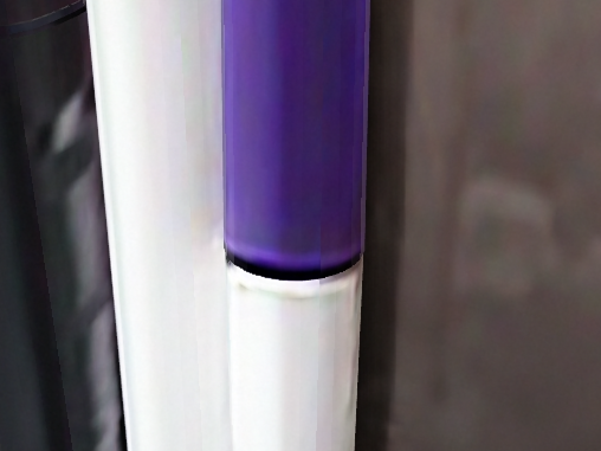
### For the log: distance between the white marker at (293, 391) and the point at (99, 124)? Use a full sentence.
The distance from the white marker at (293, 391) to the point at (99, 124) is 3.0 cm.

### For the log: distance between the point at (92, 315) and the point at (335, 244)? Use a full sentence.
The distance from the point at (92, 315) to the point at (335, 244) is 3.1 cm.

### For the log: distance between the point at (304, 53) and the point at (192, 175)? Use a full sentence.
The distance from the point at (304, 53) to the point at (192, 175) is 1.7 cm.

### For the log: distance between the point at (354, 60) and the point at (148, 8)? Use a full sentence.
The distance from the point at (354, 60) to the point at (148, 8) is 1.7 cm.

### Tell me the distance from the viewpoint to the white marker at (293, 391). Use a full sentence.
Looking through the camera, the white marker at (293, 391) is about 9.4 cm away.

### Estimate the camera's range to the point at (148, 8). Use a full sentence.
The estimated depth of the point at (148, 8) from the camera is 8.3 cm.

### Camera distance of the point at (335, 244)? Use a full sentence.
The point at (335, 244) appears at a camera distance of 8.8 cm.

